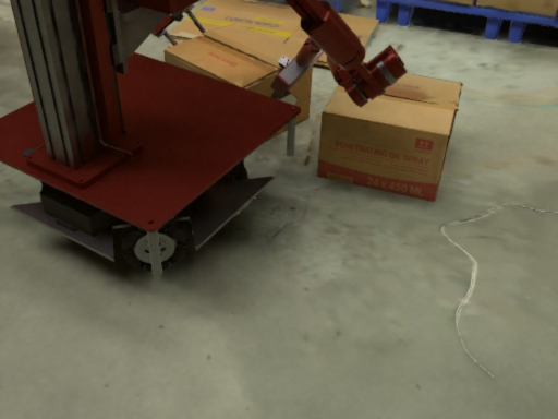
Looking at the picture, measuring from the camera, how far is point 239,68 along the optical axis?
1816mm

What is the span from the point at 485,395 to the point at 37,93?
3.453 ft

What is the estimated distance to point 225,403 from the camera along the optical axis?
1.201 metres

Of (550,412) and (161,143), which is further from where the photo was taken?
(161,143)

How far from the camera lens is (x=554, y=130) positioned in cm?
202.2

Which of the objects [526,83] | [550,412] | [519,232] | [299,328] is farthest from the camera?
[526,83]

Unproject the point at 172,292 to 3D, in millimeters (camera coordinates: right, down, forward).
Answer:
(-238, 187, 1420)

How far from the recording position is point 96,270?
4.821ft

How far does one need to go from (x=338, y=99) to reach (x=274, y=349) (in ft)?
2.396

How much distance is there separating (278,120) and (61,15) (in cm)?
56.2

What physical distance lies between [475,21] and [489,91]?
64.0cm

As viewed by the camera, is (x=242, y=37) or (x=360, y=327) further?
(x=242, y=37)

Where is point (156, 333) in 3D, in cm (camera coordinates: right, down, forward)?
(-25.7, 26.0, 132.8)

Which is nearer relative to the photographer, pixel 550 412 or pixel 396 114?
pixel 550 412

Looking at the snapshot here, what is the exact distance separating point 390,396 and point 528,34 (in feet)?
6.389

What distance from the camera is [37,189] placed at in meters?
1.702

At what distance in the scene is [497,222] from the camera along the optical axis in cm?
165.1

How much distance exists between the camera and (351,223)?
163.0cm

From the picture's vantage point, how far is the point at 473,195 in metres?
1.737

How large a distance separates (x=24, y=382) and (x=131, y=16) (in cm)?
73.8

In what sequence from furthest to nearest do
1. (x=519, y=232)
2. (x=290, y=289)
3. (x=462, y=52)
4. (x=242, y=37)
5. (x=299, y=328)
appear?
(x=462, y=52) → (x=242, y=37) → (x=519, y=232) → (x=290, y=289) → (x=299, y=328)

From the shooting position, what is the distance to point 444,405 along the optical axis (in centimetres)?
121.1

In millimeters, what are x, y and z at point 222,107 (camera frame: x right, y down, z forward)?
(-138, -251, 1559)
